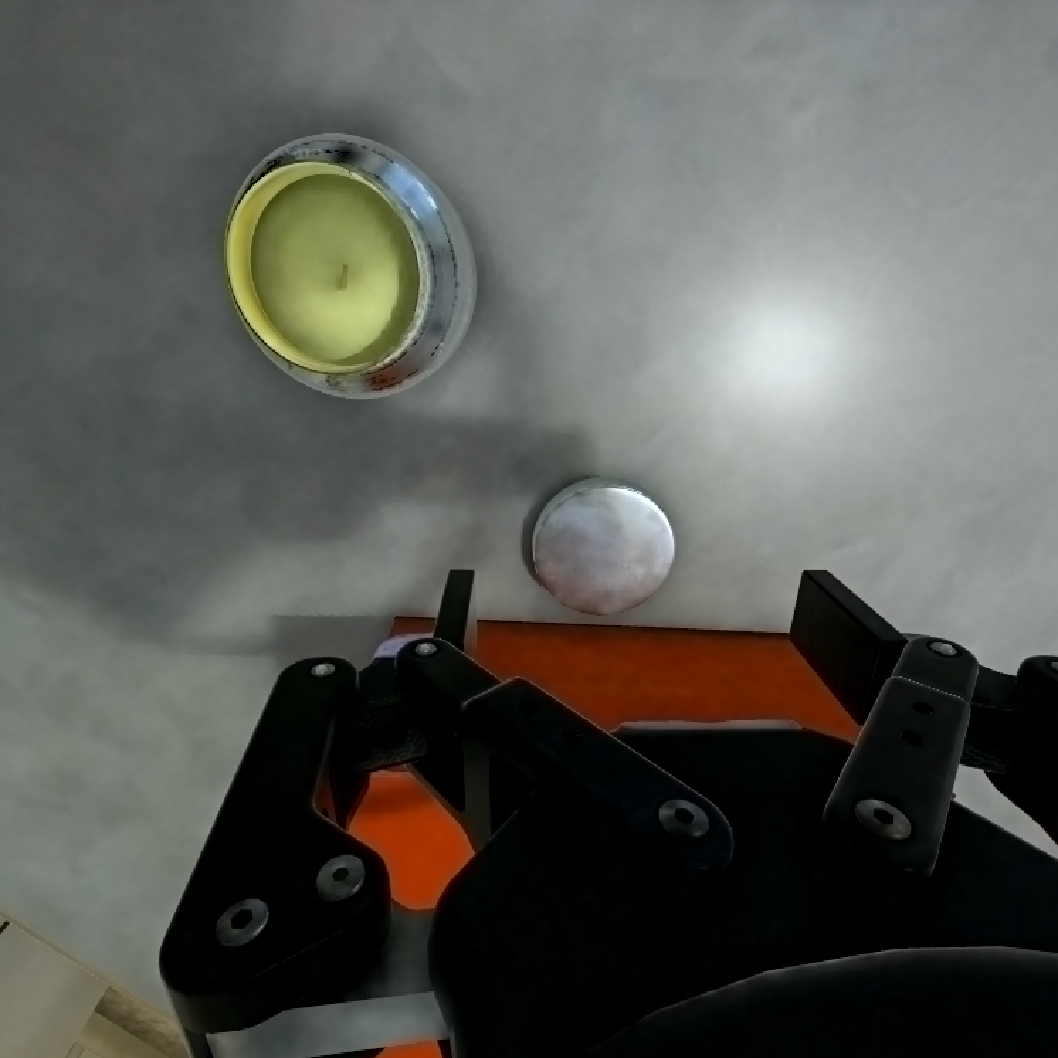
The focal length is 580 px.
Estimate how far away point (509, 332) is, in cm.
23.7
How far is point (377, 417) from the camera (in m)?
0.250
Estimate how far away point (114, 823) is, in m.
0.342
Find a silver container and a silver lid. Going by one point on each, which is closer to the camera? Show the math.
Silver container: at (345, 292), depth ≈ 19.0 cm
Silver lid: at (593, 562), depth ≈ 26.2 cm
Compare the depths: 19.0 < 26.2
Closer: silver container
